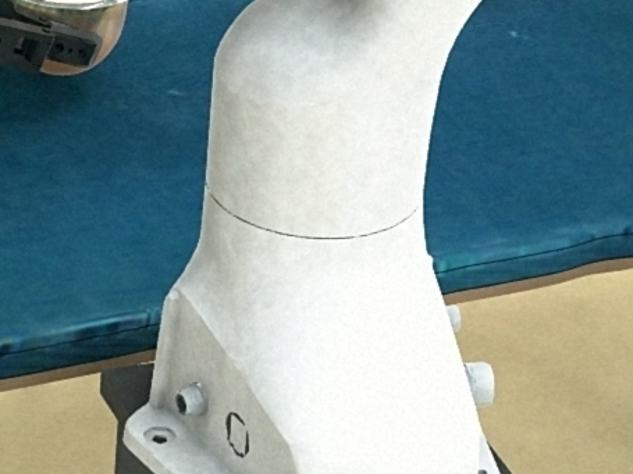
Between the surface at (562, 32) and the surface at (93, 262), what's the distance?
A. 0.2 metres B. 0.1 metres C. 0.4 metres D. 0.3 metres
-> C. 0.4 metres
Between the surface at (111, 79) and the surface at (125, 452), what's the distance?
A. 1.4 metres B. 0.7 metres C. 0.3 metres
-> C. 0.3 metres
Between the surface at (337, 47) and the surface at (86, 174), what's the distance?
A. 0.4 metres B. 0.2 metres
-> A. 0.4 metres
What is the depth value of the surface at (125, 452)?
A. 4.5 metres B. 6.4 metres C. 2.3 metres D. 3.2 metres
-> C. 2.3 metres
the depth at the surface at (93, 262)?
A. 1.7 metres B. 1.2 metres C. 2.4 metres
-> C. 2.4 metres
Say the depth of the surface at (111, 79).
A. 3.9 metres B. 2.5 metres C. 6.0 metres D. 9.3 metres
-> B. 2.5 metres
Please verify whether the lens is less than 4 metres from the surface at (562, 32).
A. Yes B. No
-> A. Yes
what depth is the surface at (86, 174) at
A. 2.4 metres B. 5.2 metres
-> A. 2.4 metres
